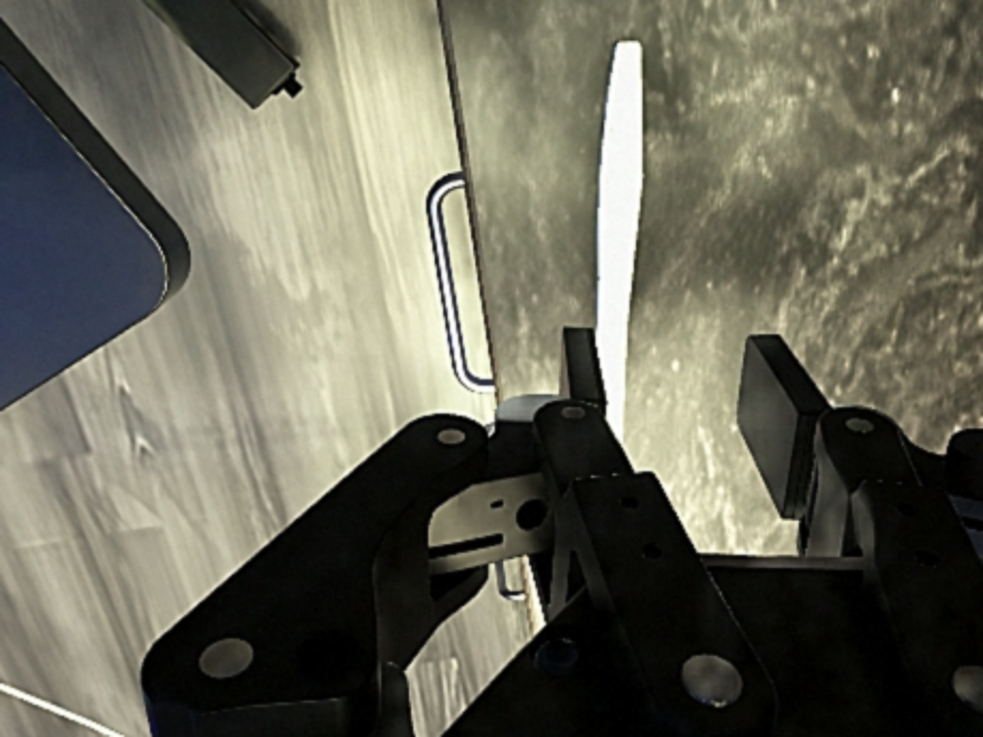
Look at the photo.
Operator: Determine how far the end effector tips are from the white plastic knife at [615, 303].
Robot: 6.0 cm
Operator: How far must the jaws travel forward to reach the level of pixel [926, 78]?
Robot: 7.2 cm
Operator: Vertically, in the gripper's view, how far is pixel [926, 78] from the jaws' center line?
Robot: up 5.5 cm
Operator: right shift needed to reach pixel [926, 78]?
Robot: yes
